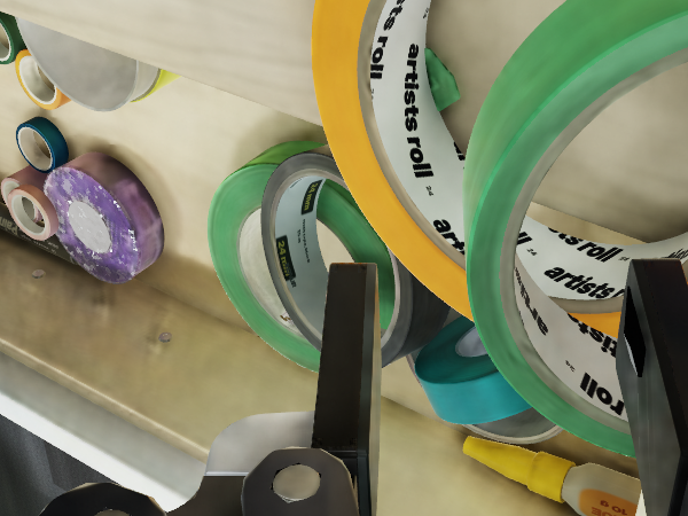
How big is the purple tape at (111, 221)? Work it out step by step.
Real span ≈ 7.1 cm
Edges: (68, 162), (140, 271)
Apparent span = √((140 − 68)² + (271 − 162)²) = 131 px
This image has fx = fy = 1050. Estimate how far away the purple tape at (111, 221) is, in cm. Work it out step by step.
Depth = focal length × real span / apparent span = 1050 × 7.1 / 131 = 56.9 cm
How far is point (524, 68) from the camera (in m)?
0.162
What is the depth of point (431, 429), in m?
0.538
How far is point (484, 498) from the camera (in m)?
0.503
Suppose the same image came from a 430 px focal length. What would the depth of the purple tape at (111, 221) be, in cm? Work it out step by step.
Depth = focal length × real span / apparent span = 430 × 7.1 / 131 = 23.3 cm
